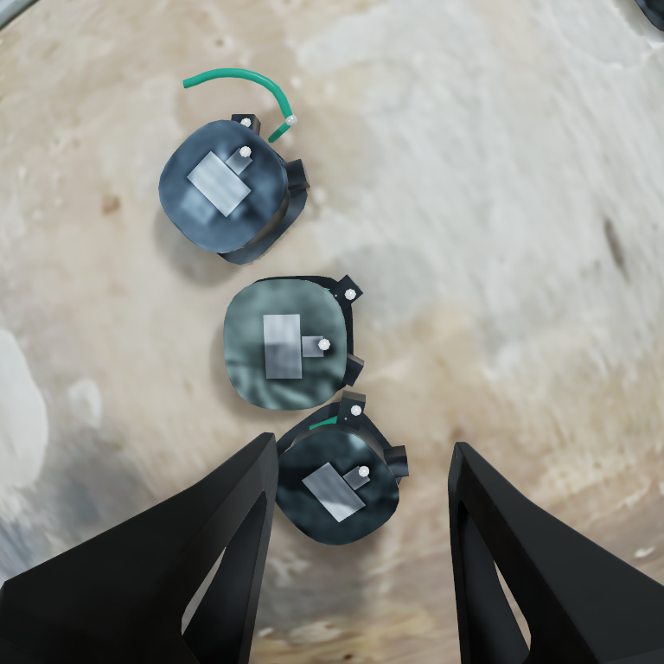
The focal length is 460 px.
Report the horizontal and vertical correction that brings the gripper in line with the black component @ (228,213).

3.5cm left and 5.5cm up, then it's aligned.

How far across, left or right, is the spot at pixel (267,278) from the jaws?

Best guess: 3.0cm left.

Work out how far the black component @ (228,213) is from the camera's viewpoint.

Depth: 11.0cm.

Which ways, and how much each, should the gripper shift so its fingertips land on the spot at pixel (291,317)?

Head 1.8cm left, 3.0cm up and 1.8cm forward.

How far is the spot at pixel (267,278) from where the picture was taken?

The spot at pixel (267,278) sits about 13.2cm away.

Looking through the wrist camera, do I go up or down to face the spot at pixel (267,278) head-on?

Go up to aim at the spot at pixel (267,278).

